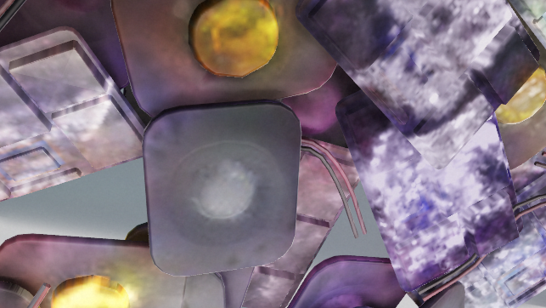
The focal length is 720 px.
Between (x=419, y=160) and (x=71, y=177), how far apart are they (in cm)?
9.2

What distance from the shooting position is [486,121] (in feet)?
0.630

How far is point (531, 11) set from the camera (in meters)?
0.178

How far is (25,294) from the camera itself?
18.1 centimetres

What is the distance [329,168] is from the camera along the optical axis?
0.625 ft

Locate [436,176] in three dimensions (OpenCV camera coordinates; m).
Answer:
(0.045, 0.006, 0.196)

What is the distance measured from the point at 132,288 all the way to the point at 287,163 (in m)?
0.054

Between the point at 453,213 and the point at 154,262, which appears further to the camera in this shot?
the point at 453,213

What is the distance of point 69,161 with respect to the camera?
0.181 meters

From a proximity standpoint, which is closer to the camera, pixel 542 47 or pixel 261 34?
pixel 261 34

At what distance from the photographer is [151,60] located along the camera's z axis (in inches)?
6.22

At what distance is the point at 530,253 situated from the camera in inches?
9.04

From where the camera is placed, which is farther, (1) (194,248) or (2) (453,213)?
(2) (453,213)

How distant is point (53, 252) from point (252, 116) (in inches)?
2.44

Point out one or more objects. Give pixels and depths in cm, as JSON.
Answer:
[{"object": "yellow-domed square plate", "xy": [220, 15], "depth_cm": 15.3}, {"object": "grey rounded-square plate", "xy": [240, 188], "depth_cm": 17.6}, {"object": "circuit board", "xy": [429, 83], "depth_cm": 17.9}]

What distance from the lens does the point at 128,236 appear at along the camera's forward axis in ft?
0.642

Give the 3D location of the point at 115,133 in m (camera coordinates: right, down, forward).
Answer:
(-0.038, -0.005, 0.173)

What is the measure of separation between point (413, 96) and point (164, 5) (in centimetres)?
6.5
